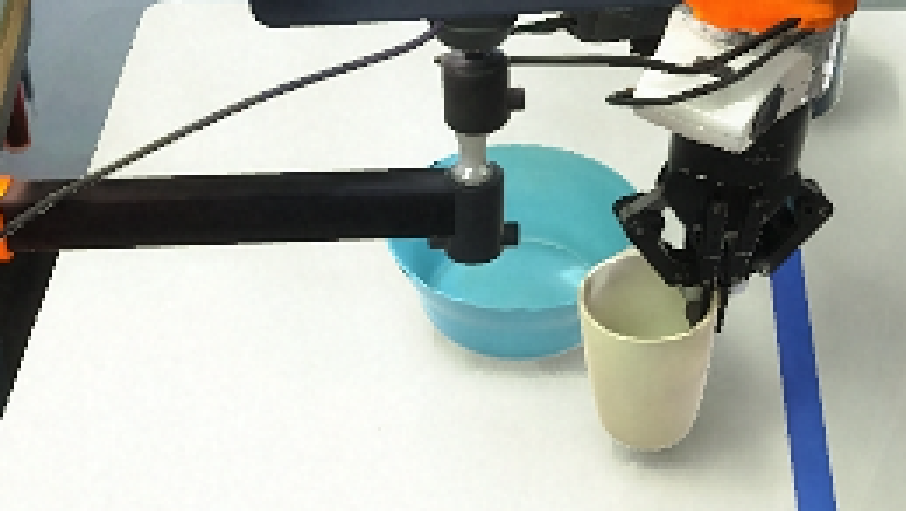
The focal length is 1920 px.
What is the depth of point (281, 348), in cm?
126.7
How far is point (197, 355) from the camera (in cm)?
126.2
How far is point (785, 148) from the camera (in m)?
1.04
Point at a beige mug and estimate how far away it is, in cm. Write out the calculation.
Position in the image: (641, 355)
Opposite edges: (584, 339), (709, 359)
Span in the image = √((709 − 584)² + (359 − 339)²) = 127 px
Real span ≈ 7.4 cm
Depth = focal length × real span / span in the image = 1920 × 7.4 / 127 = 111.9 cm
